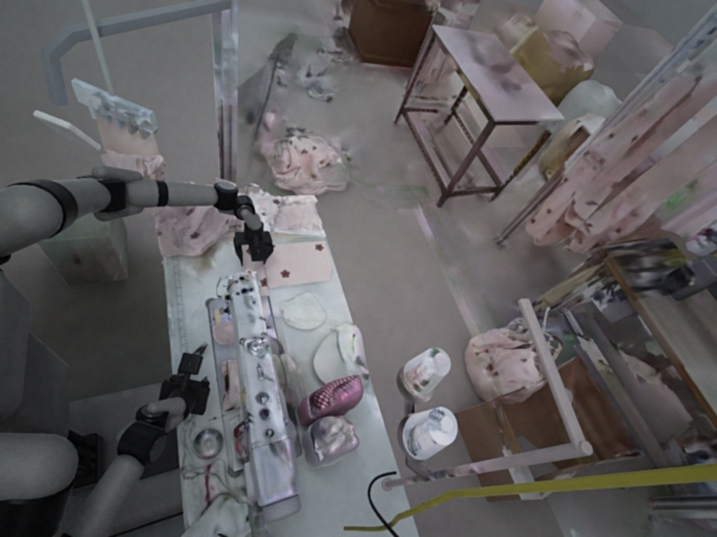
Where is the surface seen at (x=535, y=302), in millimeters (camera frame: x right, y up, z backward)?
(1089, -209, -2341)

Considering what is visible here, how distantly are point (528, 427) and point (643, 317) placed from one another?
2.644 feet

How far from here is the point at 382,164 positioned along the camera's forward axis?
9.422 ft

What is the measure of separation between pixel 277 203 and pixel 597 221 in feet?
5.830

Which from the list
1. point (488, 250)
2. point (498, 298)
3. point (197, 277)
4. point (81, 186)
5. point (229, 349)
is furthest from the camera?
point (488, 250)

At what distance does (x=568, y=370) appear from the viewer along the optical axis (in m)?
1.962

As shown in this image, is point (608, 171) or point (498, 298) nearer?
point (608, 171)

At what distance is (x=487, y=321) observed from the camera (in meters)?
2.355

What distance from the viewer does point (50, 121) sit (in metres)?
0.800

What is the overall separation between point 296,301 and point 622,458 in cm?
162.4

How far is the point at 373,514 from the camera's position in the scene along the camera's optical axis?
957mm

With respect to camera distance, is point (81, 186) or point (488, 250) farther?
point (488, 250)

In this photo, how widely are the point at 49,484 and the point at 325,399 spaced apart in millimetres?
512

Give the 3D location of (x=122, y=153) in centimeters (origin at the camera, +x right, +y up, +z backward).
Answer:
(-59.9, 29.3, -96.6)

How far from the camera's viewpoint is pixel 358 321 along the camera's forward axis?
83.31 inches

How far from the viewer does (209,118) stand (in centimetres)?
263.9

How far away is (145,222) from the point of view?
2088 millimetres
